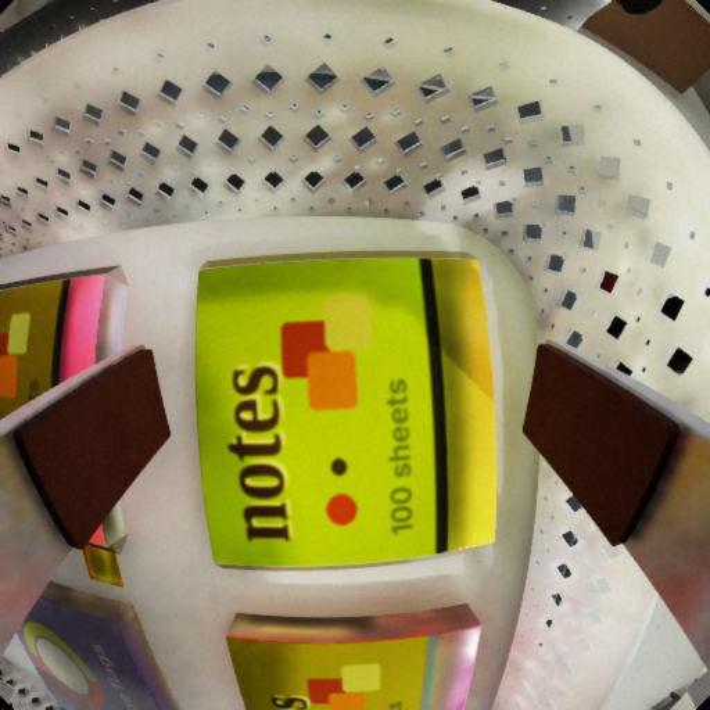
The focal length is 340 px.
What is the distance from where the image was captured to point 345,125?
6.8cm

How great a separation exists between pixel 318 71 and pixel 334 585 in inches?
7.60

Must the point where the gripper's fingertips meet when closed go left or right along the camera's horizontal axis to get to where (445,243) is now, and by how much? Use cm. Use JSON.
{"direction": "right", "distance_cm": 3.1}

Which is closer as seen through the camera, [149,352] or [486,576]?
[149,352]

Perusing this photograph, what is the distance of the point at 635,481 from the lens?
0.120 feet

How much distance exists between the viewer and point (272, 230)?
0.098m

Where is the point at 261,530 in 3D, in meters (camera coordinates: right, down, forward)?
(-0.023, 0.044, 0.074)

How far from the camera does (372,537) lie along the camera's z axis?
76 millimetres

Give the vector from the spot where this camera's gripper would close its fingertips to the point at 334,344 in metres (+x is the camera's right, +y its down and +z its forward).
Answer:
(-0.002, -0.011, 0.008)

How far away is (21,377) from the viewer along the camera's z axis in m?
0.073

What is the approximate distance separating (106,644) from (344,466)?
113 mm

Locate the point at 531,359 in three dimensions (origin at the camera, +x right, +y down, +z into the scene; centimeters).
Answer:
(5.7, 0.2, 9.9)

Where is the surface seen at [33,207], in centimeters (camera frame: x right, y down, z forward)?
(-11.4, -5.3, 7.4)

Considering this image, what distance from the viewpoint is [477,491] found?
0.079 meters

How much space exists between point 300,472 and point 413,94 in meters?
0.091

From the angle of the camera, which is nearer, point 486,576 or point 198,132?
point 198,132

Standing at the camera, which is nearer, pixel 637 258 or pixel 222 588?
pixel 637 258

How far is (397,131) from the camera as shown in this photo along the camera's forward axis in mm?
69

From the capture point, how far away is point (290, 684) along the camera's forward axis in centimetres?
6.8

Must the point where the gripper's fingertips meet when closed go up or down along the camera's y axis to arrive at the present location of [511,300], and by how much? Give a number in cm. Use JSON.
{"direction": "up", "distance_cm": 2.7}

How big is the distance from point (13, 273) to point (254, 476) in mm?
140

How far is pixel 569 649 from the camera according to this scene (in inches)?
2.48

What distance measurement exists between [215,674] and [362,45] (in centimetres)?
18.8

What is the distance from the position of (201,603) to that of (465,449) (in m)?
0.097

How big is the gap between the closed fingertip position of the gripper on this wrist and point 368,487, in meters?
0.024
